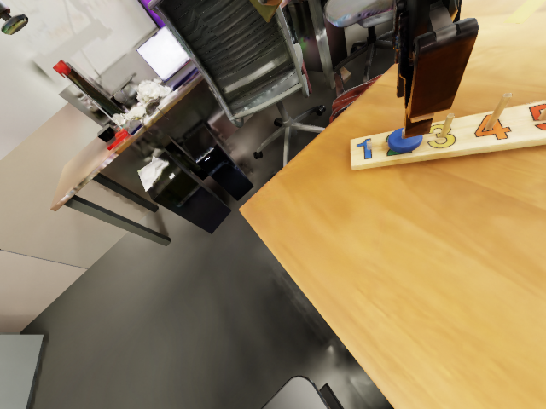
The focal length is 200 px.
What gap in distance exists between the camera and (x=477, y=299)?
16.9cm

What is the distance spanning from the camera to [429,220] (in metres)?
0.215

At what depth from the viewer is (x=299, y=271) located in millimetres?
247

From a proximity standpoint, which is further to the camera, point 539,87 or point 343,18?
point 343,18

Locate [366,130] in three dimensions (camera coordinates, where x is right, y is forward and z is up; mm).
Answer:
(150, 316, 119)

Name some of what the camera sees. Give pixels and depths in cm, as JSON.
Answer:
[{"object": "wooden peg board", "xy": [520, 120], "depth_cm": 21.5}, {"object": "blue ring", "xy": [409, 142], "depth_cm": 24.7}]

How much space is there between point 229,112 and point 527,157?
4.037 ft

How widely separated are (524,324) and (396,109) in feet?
0.955

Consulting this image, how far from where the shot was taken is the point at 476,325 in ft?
0.532

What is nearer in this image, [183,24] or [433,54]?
[433,54]

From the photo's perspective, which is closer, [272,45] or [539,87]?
[539,87]

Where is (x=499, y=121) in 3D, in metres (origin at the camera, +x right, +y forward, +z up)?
(0.258, 0.224, 0.095)

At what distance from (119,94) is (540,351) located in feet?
5.800

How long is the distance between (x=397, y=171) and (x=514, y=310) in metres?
0.166

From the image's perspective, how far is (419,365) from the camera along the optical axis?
0.165m

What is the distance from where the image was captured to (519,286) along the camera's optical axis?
0.534 ft

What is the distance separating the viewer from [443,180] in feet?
0.753

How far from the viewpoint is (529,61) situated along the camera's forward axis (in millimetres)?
257
